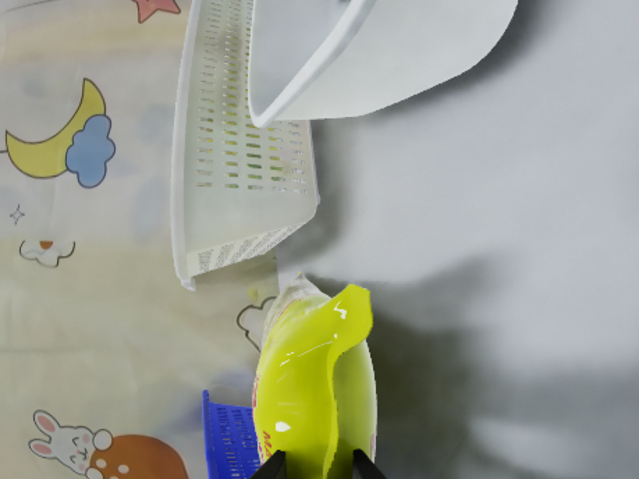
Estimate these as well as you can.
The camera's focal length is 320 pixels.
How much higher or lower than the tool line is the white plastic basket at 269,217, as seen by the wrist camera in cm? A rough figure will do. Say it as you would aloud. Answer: up: eight centimetres
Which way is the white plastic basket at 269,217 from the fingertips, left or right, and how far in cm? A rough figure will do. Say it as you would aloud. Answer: left: three centimetres
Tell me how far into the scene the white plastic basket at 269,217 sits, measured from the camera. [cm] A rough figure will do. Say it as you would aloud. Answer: twenty centimetres
